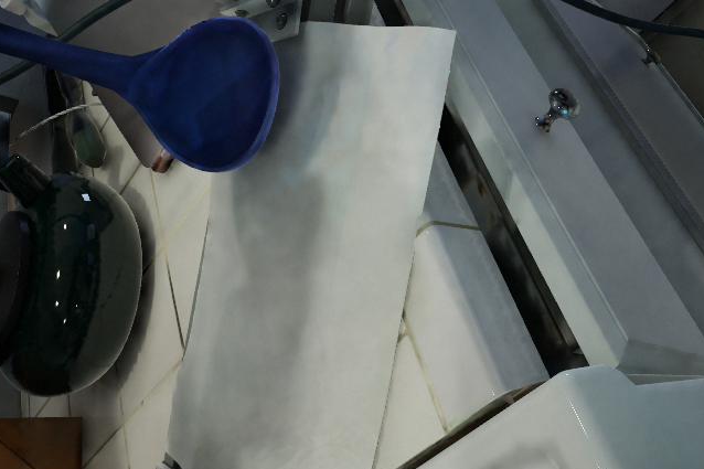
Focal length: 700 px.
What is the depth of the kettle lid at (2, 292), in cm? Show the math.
True size ≈ 11.3 cm
Edges: (2, 216), (2, 343)
Apparent size = 343 - 216 = 127 px
Distance = focal length × true size / apparent size = 700 × 11.3 / 127 = 62.3 cm
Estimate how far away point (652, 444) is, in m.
0.292
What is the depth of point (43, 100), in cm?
87.4
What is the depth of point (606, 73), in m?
0.752
